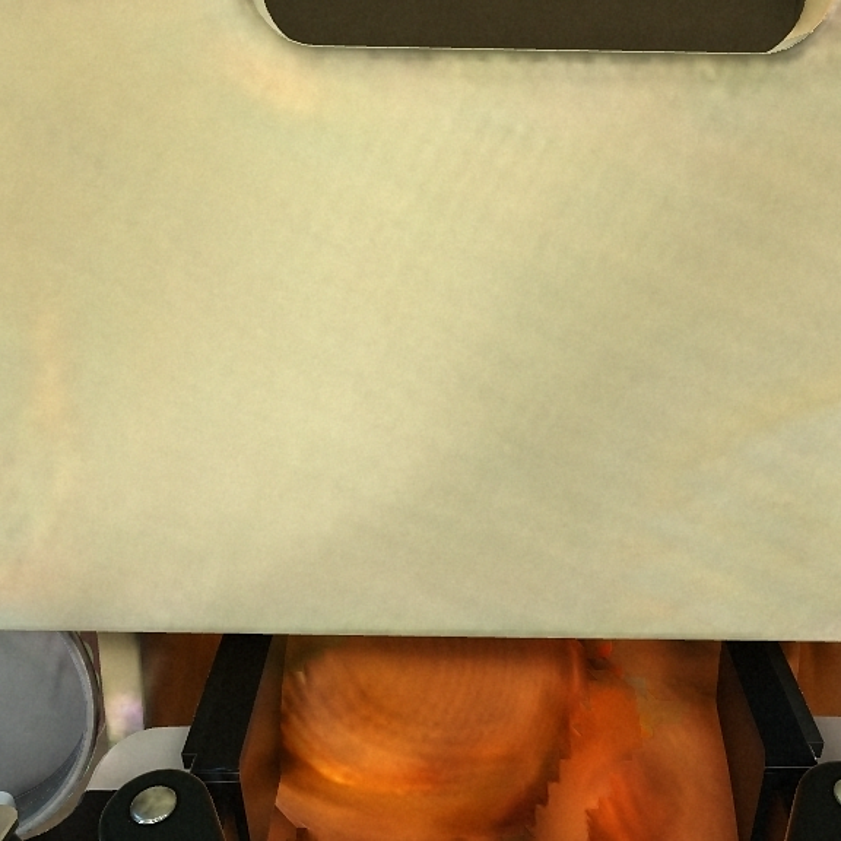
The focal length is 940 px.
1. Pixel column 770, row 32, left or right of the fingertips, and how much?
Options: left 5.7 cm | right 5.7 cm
right 5.7 cm
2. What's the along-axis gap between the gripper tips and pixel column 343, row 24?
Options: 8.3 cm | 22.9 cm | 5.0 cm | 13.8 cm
8.3 cm
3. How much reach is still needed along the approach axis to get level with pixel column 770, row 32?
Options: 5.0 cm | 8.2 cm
8.2 cm
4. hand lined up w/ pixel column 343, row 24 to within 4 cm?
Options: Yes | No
No
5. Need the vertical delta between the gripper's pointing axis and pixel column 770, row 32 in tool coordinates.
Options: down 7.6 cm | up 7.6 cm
up 7.6 cm
